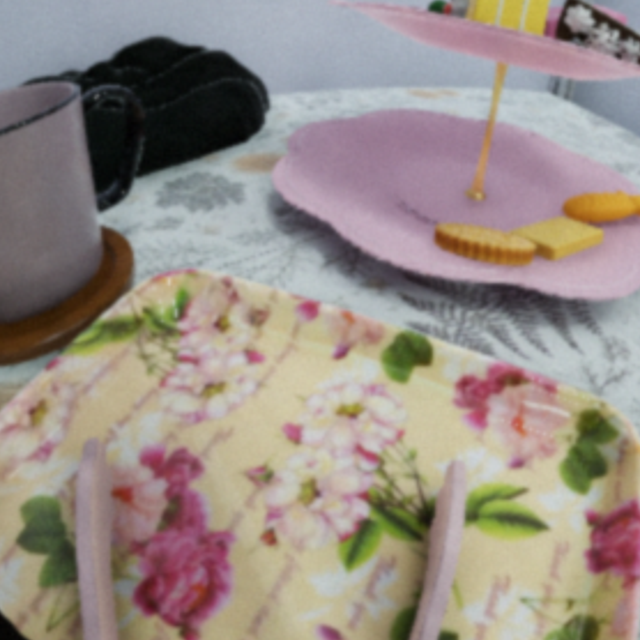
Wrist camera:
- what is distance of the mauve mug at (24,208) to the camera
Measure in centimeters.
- 18.5 centimeters
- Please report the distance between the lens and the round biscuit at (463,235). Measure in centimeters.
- 24.2 centimeters
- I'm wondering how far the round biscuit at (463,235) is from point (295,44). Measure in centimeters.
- 40.3 centimeters
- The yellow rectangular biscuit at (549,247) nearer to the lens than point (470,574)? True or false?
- False
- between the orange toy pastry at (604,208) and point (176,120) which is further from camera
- Point (176,120)
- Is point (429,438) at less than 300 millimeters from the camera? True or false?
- True
